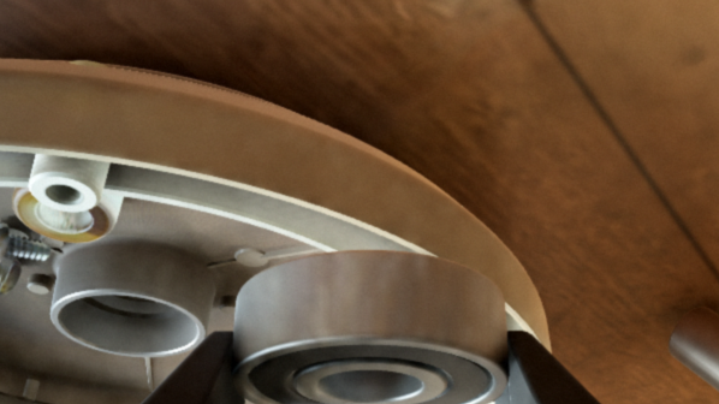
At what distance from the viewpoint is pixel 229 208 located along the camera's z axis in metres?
0.140

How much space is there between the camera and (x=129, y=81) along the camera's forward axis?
0.410 feet

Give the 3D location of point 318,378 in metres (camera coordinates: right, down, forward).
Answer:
(-0.005, 0.020, 0.095)

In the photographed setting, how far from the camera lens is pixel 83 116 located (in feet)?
0.387

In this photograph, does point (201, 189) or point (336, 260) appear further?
point (201, 189)

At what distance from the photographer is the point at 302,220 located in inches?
5.76

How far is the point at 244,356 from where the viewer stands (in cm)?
9.1

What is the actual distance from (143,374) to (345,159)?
15.7 cm

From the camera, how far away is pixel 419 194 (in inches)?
5.47

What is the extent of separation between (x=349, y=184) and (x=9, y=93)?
1.95 inches

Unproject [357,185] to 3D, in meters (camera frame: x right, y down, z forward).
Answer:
(0.000, -0.002, 0.130)

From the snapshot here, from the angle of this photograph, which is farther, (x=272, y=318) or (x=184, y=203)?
(x=184, y=203)

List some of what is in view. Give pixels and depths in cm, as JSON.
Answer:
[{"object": "silver ball bearing", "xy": [327, 345], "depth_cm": 8.6}]

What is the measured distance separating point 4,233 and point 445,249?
10.4 centimetres

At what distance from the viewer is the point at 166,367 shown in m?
0.259

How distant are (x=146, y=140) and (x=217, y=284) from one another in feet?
0.328

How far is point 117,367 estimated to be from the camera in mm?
259

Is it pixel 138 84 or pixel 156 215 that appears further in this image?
pixel 156 215
